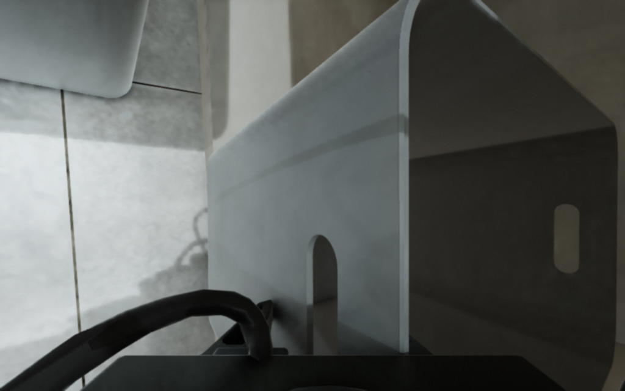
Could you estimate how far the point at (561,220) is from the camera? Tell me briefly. Roughly 38.9 cm.
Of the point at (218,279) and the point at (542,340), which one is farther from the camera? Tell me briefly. The more distant is the point at (542,340).
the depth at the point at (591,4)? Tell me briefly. 35.3 cm.
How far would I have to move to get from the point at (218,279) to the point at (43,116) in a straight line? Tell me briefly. Around 24.7 cm, point to point.
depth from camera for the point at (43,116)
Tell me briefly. 26.6 cm.
